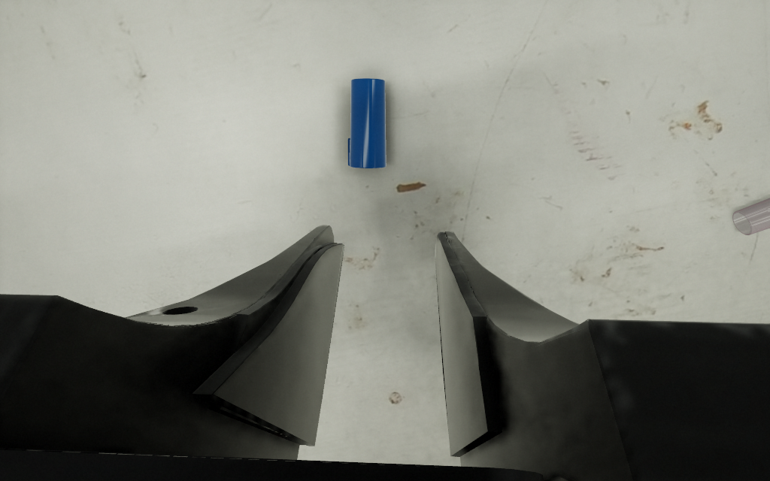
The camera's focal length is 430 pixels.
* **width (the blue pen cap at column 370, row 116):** 1.4 cm
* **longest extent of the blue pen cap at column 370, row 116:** 3.5 cm
